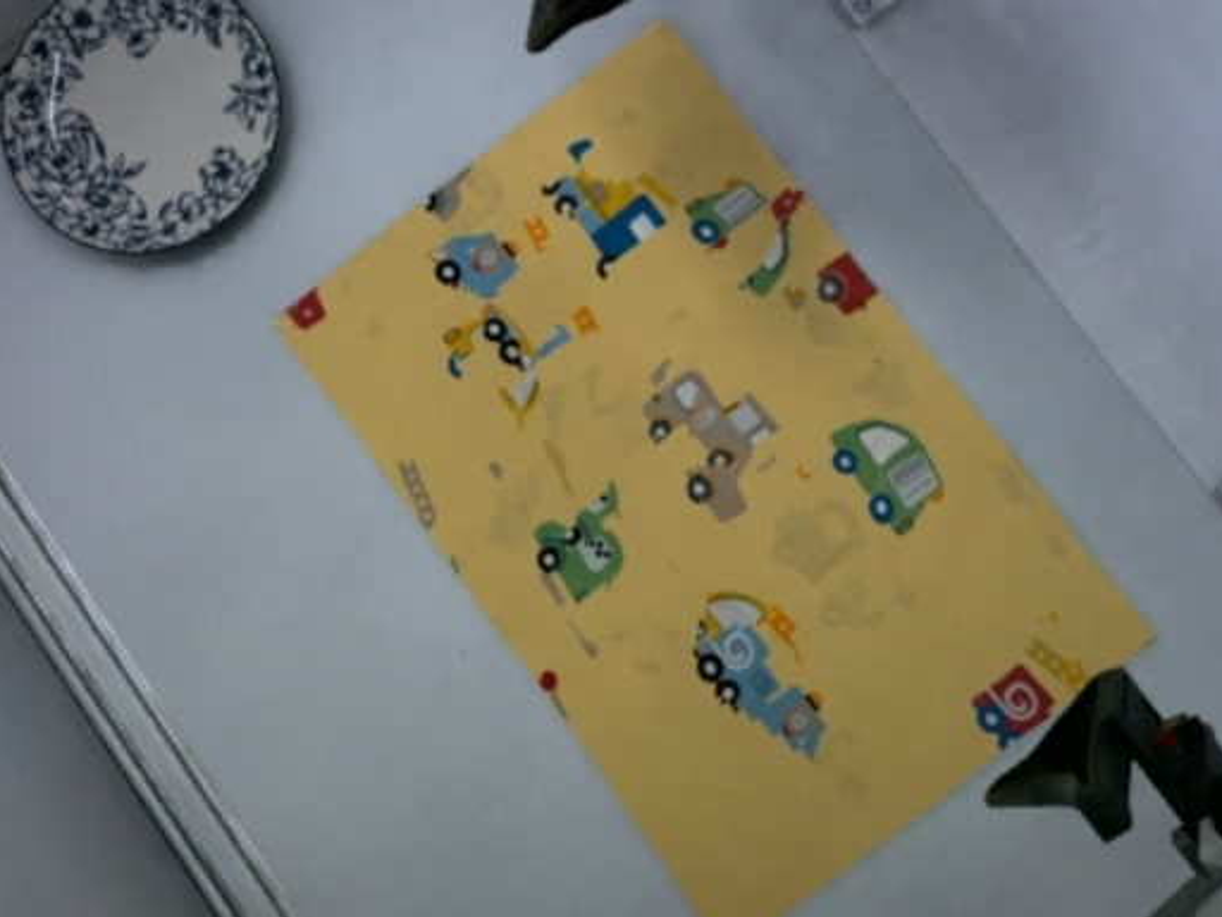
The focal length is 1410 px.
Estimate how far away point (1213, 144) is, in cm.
98.2
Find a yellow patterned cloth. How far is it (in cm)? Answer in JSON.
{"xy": [712, 638], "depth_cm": 100.1}
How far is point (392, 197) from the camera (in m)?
1.048
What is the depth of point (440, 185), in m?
1.044
